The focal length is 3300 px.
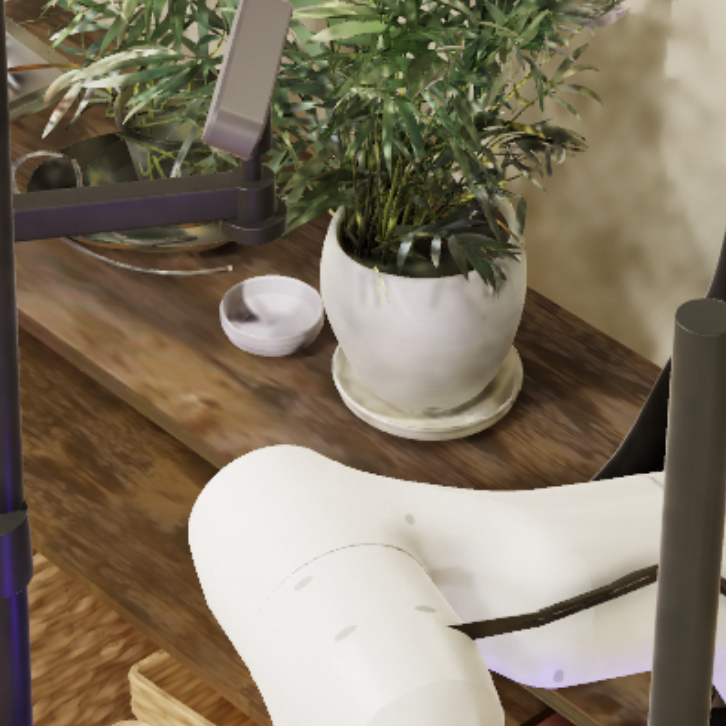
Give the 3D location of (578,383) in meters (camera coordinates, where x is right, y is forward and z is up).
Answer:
(0.183, 2.803, -0.017)

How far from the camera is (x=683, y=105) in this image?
105.93 inches

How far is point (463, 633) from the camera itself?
1736 millimetres

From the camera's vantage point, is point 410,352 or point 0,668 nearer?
point 0,668

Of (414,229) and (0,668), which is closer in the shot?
(0,668)

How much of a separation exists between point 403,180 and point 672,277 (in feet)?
0.996

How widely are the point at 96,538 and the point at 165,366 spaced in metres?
0.332

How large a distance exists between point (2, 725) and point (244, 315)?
843 mm

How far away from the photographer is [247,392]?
9.182 feet

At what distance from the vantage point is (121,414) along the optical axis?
128.04 inches

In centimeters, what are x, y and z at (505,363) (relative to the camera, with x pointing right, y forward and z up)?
(12.1, 281.5, 0.0)

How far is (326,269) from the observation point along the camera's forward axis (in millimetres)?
2695

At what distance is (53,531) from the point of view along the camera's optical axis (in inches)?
122.62

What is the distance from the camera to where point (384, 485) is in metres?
1.817

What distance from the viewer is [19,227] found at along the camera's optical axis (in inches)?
89.18

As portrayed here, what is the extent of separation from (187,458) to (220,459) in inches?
18.34

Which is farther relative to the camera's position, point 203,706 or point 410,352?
point 203,706

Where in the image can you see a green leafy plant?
(410, 288)
